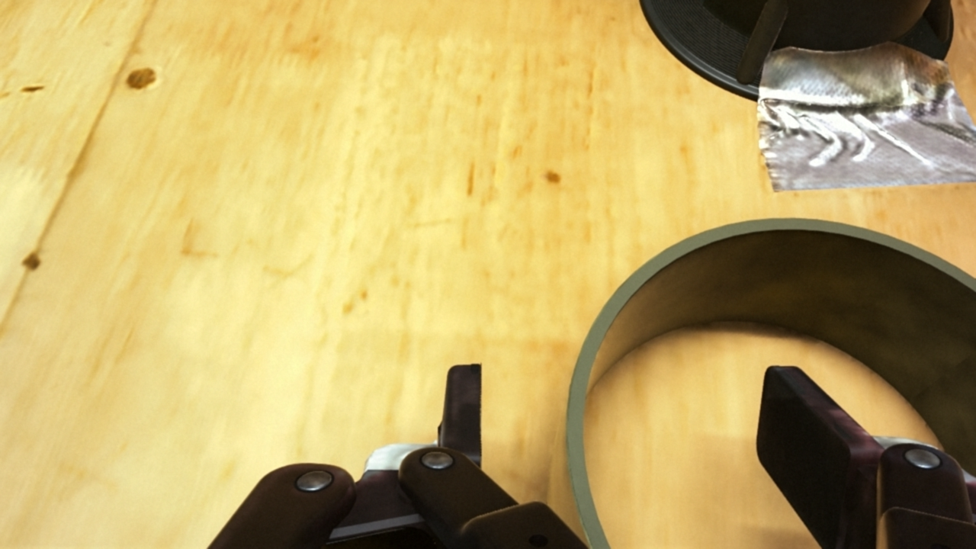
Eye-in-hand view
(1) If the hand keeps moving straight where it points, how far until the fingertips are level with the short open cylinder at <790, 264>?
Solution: 0.018m
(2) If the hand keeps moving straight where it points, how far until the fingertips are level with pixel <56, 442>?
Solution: 0.016m
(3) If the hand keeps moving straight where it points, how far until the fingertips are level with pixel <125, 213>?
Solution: 0.065m
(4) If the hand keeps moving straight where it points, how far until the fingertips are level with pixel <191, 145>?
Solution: 0.083m
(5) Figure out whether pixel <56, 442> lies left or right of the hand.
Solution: left
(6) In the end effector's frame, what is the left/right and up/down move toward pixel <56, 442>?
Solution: 0.131m to the left and 0.019m down
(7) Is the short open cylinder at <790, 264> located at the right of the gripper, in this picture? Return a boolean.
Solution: true
